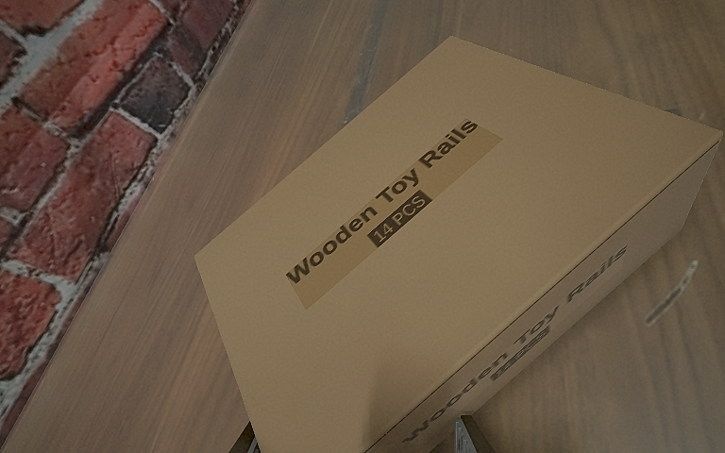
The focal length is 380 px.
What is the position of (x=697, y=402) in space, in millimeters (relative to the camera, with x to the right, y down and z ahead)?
(133, 70, 150)

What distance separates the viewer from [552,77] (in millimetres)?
176

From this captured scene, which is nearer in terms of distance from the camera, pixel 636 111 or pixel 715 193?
pixel 636 111

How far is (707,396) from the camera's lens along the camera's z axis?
149 mm

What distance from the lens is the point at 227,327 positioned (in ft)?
0.60

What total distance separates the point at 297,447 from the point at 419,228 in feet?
0.32

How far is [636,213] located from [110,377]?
36.5cm

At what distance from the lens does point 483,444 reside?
147 millimetres

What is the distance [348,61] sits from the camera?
393mm

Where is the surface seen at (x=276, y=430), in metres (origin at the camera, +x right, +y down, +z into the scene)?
(-0.033, 0.078, 0.145)

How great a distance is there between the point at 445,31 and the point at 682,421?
1.080ft

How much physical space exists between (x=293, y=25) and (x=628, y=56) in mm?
397

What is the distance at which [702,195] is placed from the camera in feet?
0.61

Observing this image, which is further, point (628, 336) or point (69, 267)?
point (69, 267)

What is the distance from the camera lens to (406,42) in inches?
14.40

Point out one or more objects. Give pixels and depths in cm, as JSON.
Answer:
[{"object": "brown cardboard box", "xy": [356, 281], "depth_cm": 16.4}]

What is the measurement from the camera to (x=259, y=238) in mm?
206

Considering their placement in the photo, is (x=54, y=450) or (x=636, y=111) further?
(x=54, y=450)
